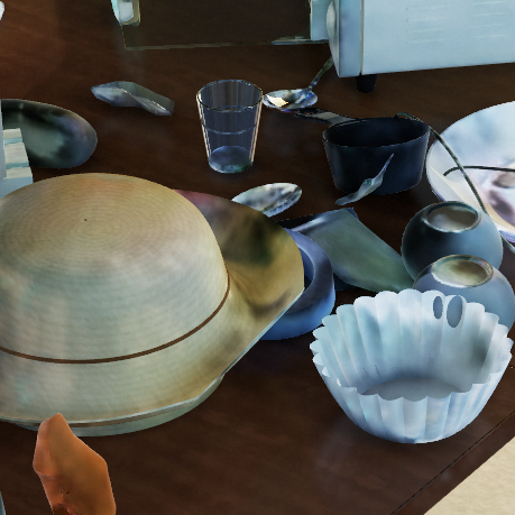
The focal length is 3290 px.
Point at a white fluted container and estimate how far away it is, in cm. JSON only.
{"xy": [402, 373], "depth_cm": 235.4}
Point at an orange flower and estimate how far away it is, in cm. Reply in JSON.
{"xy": [81, 497], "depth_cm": 204.7}
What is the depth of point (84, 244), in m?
2.289
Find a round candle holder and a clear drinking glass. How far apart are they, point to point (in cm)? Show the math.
Round candle holder: pixel (466, 284), depth ≈ 235.8 cm
Clear drinking glass: pixel (224, 127), depth ≈ 257.0 cm
Offset in the image plane ≈ 21.6 cm
Depth offset = 257.0 - 235.8 = 21.2 cm
Straight-line distance = √(offset in the image plane² + depth offset²) = √(21.6² + 21.2²) = 30.3 cm
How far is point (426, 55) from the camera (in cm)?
268.4
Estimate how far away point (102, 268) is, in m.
2.264
